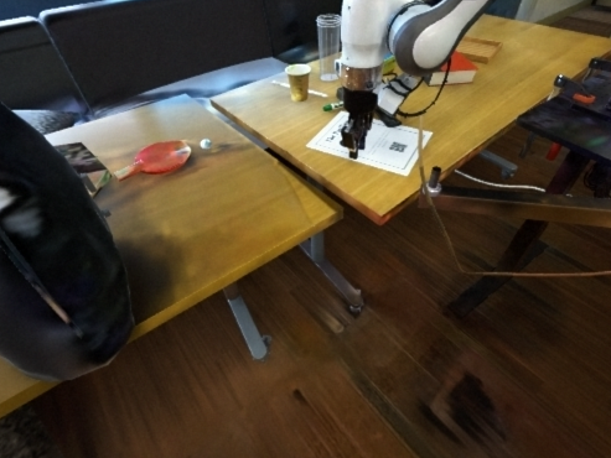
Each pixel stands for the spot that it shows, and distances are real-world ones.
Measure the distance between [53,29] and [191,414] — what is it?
1761mm

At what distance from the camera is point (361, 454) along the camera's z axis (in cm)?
105.2

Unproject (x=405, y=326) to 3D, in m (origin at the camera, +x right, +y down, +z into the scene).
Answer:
(0.394, 0.373, 1.314)

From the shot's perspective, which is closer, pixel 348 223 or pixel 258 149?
pixel 258 149

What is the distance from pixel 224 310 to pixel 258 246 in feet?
2.79

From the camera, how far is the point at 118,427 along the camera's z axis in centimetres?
113.6

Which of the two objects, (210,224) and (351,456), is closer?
(210,224)

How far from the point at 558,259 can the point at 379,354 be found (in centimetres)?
96.5

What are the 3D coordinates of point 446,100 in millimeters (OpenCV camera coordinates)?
(450, -411, 1013)

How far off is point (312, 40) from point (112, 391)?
2350 millimetres

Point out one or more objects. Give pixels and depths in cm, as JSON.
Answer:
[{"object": "brown paper cup", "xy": [301, 93], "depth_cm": 102.7}, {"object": "bat", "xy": [169, 154], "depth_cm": 84.3}, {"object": "clear plastic container", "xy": [327, 37], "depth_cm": 103.4}, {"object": "rucksack", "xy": [11, 255], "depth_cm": 38.5}]

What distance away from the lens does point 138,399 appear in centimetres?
119.0

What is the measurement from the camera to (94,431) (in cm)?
113.3

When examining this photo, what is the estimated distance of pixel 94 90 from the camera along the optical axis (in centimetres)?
170.0

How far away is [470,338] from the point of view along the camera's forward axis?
4.164 ft

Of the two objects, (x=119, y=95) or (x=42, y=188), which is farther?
(x=119, y=95)

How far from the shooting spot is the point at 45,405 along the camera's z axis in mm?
1192

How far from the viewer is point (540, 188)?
1.81 m
